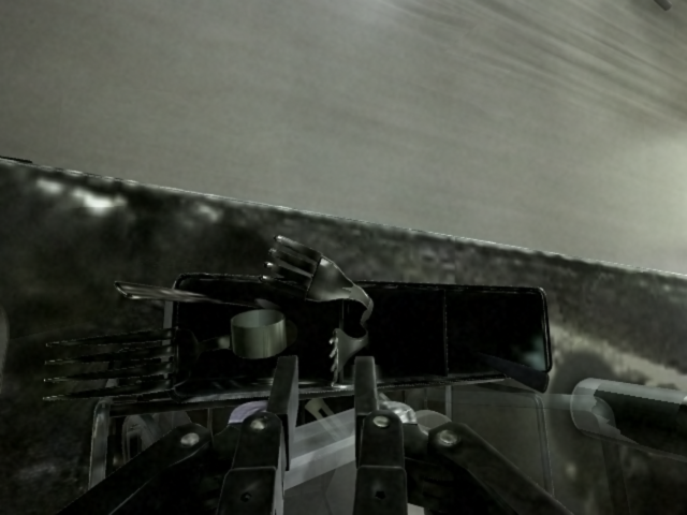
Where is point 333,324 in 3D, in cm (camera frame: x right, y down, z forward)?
(-0.6, 3.9, 25.3)

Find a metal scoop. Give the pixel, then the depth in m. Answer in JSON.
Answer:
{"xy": [250, 328], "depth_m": 0.242}

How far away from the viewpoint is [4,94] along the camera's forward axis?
1.040 m

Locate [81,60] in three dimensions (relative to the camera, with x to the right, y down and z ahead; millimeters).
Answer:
(-681, -511, 1121)

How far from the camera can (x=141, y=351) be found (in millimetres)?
181

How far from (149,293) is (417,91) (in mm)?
1595

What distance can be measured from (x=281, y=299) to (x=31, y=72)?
1.148 meters

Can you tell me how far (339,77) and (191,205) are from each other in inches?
48.57

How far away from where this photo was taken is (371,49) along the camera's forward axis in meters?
1.531

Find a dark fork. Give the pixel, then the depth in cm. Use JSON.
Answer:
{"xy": [184, 344], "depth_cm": 20.0}

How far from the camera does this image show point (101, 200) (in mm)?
339

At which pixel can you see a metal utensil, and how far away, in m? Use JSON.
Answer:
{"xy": [147, 292], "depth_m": 0.177}

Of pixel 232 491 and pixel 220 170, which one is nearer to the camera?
pixel 232 491

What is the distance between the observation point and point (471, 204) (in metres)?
1.654

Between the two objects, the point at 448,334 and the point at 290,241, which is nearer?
the point at 290,241

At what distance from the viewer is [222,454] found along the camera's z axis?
12.1 cm

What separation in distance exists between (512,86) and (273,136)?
1116 millimetres

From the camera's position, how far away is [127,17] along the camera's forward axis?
1.183 metres

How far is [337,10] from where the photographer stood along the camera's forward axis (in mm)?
1486

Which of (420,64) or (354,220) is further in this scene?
(420,64)
